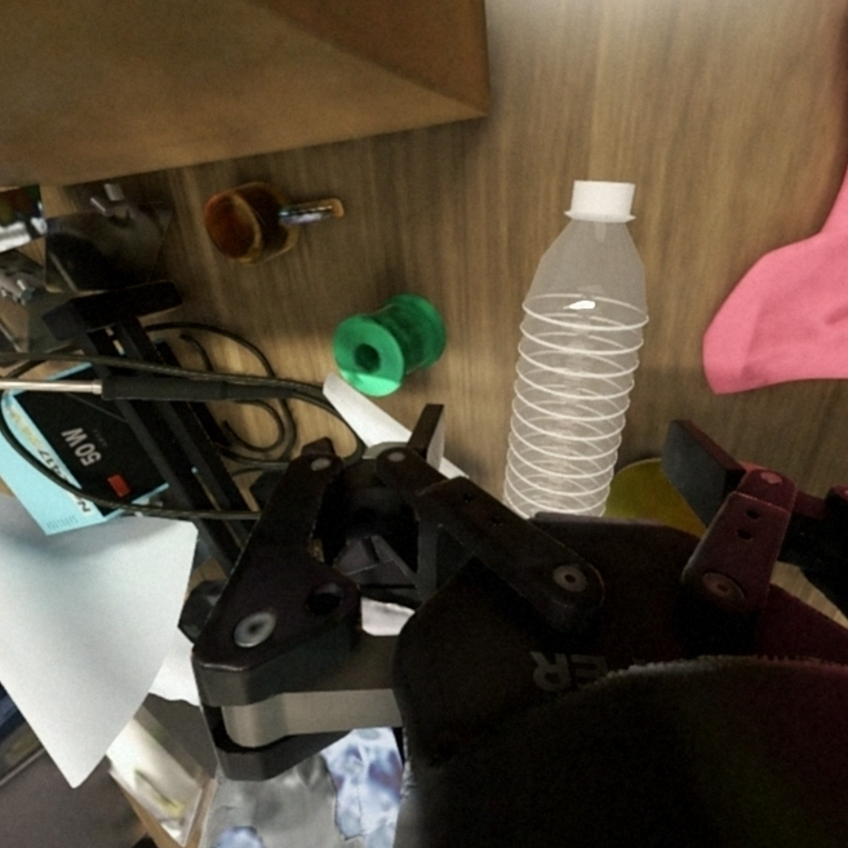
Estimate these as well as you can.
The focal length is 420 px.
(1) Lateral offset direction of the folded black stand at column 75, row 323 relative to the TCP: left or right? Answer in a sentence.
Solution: Measured against the claw, the folded black stand at column 75, row 323 lies left.
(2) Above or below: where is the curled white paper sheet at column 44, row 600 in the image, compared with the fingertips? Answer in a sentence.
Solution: The curled white paper sheet at column 44, row 600 appears below the fingertips in the image.
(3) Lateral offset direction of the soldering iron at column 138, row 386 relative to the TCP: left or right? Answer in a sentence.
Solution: Measured against the claw, the soldering iron at column 138, row 386 lies left.
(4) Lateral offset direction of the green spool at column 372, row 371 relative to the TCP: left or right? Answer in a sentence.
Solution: Measured against the claw, the green spool at column 372, row 371 lies left.
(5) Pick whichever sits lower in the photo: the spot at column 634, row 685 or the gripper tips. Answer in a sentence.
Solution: In the photo, the spot at column 634, row 685 appears lower than the gripper tips.
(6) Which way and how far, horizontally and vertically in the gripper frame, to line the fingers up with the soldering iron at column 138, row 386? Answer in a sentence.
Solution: The sideways and vertical offset from the gripper's axis to the soldering iron at column 138, row 386 is 10.1 inches left and 1.1 inches down.
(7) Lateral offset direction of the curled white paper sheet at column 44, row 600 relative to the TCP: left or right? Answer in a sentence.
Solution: Measured against the claw, the curled white paper sheet at column 44, row 600 lies left.
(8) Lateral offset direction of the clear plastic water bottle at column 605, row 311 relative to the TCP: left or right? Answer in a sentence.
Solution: Measured against the claw, the clear plastic water bottle at column 605, row 311 lies right.
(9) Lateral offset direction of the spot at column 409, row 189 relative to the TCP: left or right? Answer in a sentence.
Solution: Measured against the claw, the spot at column 409, row 189 lies left.
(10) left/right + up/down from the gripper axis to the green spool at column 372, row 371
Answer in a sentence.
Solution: In the end effector's frame, pointing the fingers straight at the green spool at column 372, row 371 calls for a shift of 3.7 inches left and 0.4 inches down.
